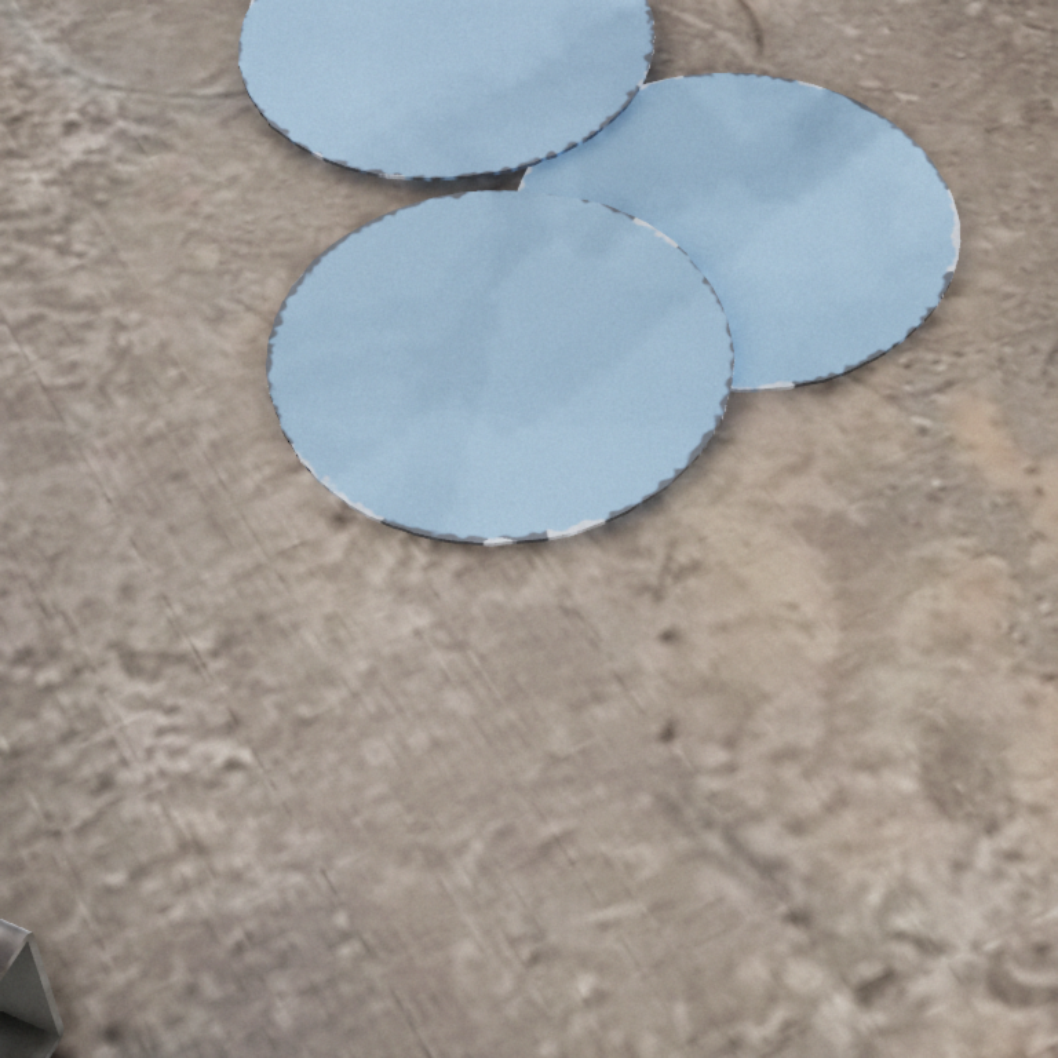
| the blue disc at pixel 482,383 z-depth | 0.650 metres |
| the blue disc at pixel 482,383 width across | 0.118 metres |
